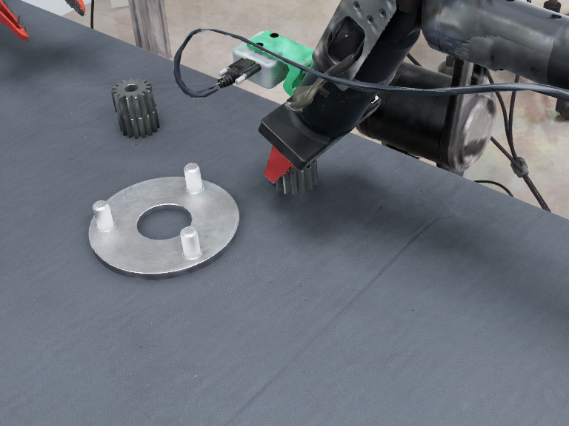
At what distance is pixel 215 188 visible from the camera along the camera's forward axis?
752 millimetres

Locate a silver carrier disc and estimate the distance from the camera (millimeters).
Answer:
(156, 258), 679 millimeters

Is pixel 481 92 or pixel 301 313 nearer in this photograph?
pixel 481 92

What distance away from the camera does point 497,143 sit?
1.228 metres

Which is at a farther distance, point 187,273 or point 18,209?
point 18,209

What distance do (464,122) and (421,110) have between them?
2.51 inches

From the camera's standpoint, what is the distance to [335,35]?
548mm

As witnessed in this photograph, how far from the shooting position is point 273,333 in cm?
61.6

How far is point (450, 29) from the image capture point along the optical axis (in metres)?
0.482

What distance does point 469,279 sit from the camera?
652 millimetres

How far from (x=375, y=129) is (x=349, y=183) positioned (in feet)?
1.364

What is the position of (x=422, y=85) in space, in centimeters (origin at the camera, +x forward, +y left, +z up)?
(111.4, -19.6, 18.1)

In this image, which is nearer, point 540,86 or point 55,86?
point 540,86

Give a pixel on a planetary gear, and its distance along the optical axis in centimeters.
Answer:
(131, 103), 81.5 centimeters

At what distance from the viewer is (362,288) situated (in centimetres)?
65.0

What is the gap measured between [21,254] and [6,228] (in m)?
0.045

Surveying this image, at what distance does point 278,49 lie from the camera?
0.639 m

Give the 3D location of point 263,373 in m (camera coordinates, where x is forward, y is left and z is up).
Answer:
(0.586, 0.016, -0.120)

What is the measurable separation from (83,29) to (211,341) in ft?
1.958
